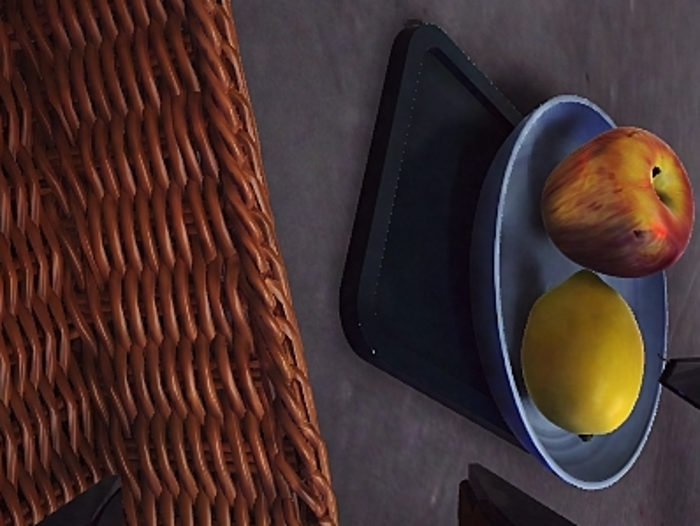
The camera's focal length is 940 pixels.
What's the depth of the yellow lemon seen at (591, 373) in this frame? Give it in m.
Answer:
0.437
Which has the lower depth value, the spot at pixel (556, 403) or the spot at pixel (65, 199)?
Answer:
spot at pixel (65, 199)
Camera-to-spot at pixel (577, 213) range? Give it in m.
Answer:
0.462
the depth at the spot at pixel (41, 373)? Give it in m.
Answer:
0.256
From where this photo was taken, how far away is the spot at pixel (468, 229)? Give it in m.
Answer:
0.457
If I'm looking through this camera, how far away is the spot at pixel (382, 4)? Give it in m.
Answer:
0.422
